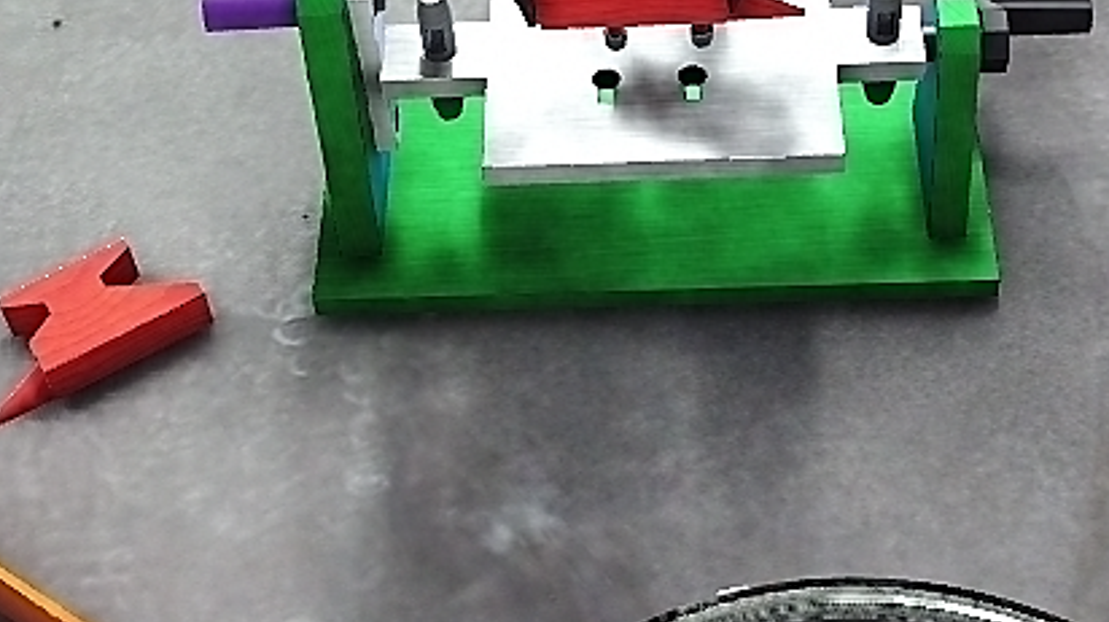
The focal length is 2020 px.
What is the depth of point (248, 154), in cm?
81.1
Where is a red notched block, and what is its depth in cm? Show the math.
Location: (76, 302)
Endpoints: (51, 272), (104, 376)
Size in the image = √((104 − 51)² + (376 − 272)²) = 117 px
Physical size ≈ 4.6 cm
Distance from the camera = focal length × physical size ÷ size in the image = 2020 × 4.6 ÷ 117 = 79.4 cm
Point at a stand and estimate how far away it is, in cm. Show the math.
Location: (582, 152)
Endpoints: (318, 130), (976, 110)
Size in the image = √((976 − 318)² + (130 − 110)²) = 658 px
Physical size ≈ 23.3 cm
Distance from the camera = focal length × physical size ÷ size in the image = 2020 × 23.3 ÷ 658 = 71.5 cm
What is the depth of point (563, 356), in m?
0.737
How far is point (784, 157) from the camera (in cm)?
67.5
